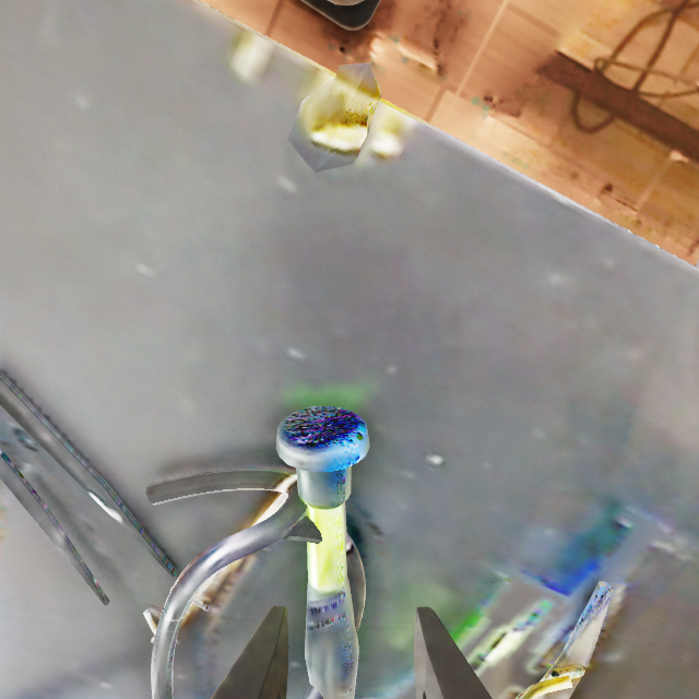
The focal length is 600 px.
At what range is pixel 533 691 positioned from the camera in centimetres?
14.5

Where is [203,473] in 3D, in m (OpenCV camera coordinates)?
(-0.031, 0.026, 0.127)

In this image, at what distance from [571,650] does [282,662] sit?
75 mm

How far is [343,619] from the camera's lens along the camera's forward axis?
130mm

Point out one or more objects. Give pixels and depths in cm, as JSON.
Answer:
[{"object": "curved grey rod", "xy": [161, 653], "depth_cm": 12.8}, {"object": "tweezers", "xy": [95, 486], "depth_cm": 12.9}]

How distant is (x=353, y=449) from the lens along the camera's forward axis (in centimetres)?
10.9

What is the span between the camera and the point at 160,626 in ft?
0.41

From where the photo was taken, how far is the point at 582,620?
0.14m

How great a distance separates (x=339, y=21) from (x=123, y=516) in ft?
2.19

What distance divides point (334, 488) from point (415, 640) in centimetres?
3.7

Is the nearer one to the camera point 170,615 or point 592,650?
point 170,615

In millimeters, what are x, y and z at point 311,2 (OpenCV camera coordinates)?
(-41, -378, 657)

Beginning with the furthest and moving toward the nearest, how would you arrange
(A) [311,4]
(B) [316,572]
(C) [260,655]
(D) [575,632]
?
(A) [311,4]
(D) [575,632]
(B) [316,572]
(C) [260,655]

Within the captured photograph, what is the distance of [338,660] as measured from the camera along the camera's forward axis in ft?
0.44

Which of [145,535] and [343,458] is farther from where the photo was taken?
[145,535]

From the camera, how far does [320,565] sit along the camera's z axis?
0.406 ft

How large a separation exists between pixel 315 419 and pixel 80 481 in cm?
5.5

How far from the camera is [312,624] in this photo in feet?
0.43
